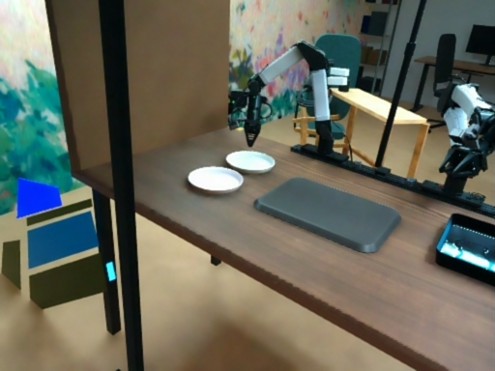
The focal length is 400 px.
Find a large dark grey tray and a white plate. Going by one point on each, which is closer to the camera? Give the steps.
Large dark grey tray: pixel (340, 226), depth ≈ 113.8 cm
White plate: pixel (236, 160), depth ≈ 155.3 cm
Comparison: 113.8 < 155.3
Answer: large dark grey tray
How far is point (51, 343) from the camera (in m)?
1.646
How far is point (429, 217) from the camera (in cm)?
126.5
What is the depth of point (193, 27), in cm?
160.5
